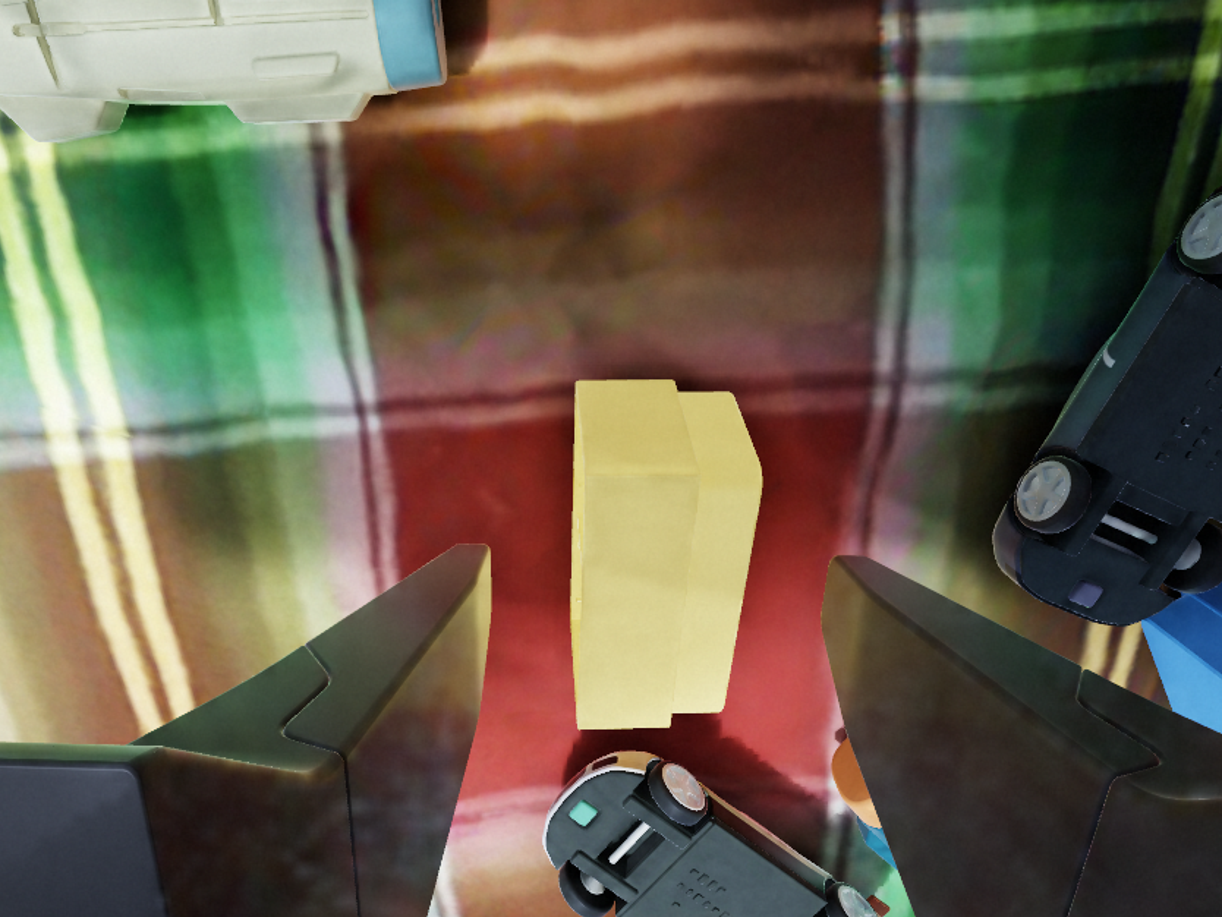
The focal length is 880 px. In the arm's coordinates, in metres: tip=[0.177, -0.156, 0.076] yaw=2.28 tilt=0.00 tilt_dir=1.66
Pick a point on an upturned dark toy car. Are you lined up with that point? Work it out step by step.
Upturned dark toy car: pixel (1123, 519)
Where the gripper would land: (650, 548)
Offset right in the picture ~ 0.063 m
Offset up in the picture ~ 0.006 m
Picture right, in the arm's axes = (cos(yaw), sin(yaw)) = (cos(2.28), sin(2.28)) = (-0.651, 0.759)
Picture up, in the arm's axes = (-sin(yaw), cos(yaw)) = (-0.759, -0.651)
Move = offset right * picture right + offset up * picture up = 0.063 * (-0.651, 0.759) + 0.006 * (-0.759, -0.651) = (-0.046, 0.044) m
Goal = tip + move = (0.177, -0.156) + (-0.046, 0.044) = (0.131, -0.112) m
Distance to move = sqrt((-0.046)**2 + 0.044**2) = 0.064 m
Lined up (within 0.02 m)? 0.064 >= 0.02, so no
